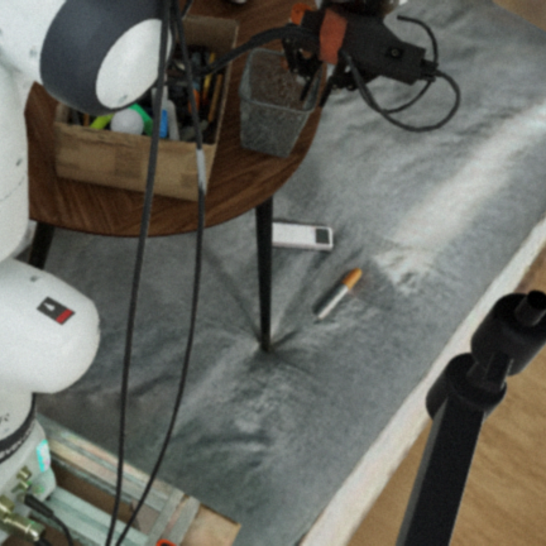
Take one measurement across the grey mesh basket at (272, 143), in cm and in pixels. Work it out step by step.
Physical size ≈ 9.4 cm
Edges: (238, 94), (311, 112)
Size in pixels = √((311 − 238)² + (112 − 94)²) = 75 px
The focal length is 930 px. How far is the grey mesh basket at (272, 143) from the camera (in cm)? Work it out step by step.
Distance = focal length × physical size ÷ size in pixels = 930 × 9.4 ÷ 75 = 116.6 cm
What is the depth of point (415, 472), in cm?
204.4
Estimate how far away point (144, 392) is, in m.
1.562
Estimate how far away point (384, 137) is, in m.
1.943
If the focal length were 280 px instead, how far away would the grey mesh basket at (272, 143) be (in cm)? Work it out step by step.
Distance = focal length × physical size ÷ size in pixels = 280 × 9.4 ÷ 75 = 35.1 cm
